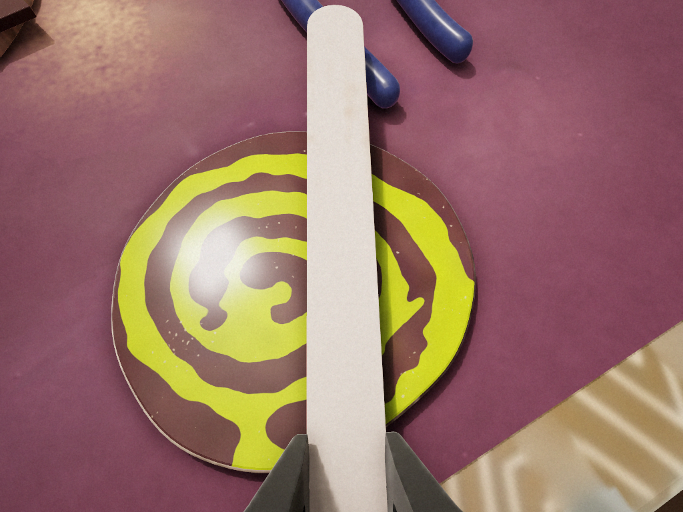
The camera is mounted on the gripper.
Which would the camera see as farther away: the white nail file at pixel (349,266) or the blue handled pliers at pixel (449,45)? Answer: the blue handled pliers
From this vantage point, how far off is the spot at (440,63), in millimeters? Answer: 184 millimeters
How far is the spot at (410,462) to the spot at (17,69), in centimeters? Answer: 21.0 centimeters
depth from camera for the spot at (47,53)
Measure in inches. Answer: 7.3 inches
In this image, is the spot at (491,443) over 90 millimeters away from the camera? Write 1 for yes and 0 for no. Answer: 1
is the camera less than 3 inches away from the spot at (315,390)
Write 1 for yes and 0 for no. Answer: 0
